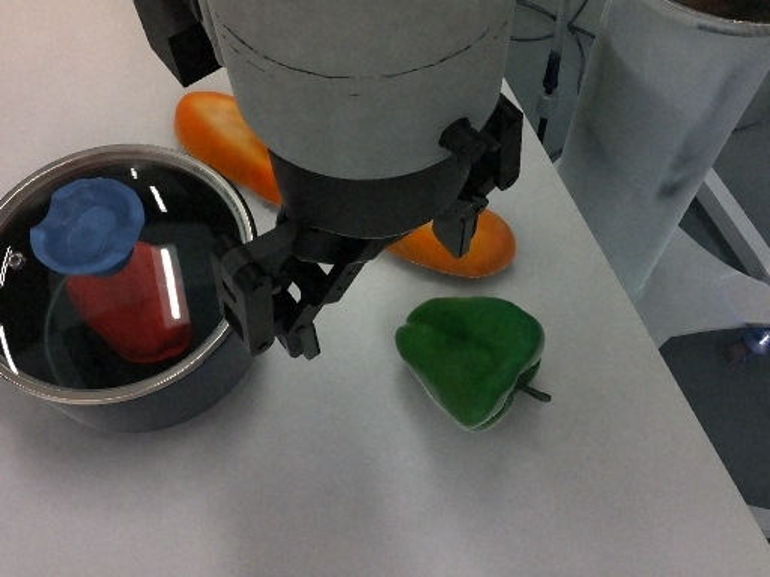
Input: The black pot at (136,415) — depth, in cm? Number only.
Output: 48.2
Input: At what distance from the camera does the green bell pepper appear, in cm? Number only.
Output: 47.3
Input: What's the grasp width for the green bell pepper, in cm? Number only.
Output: 8.1
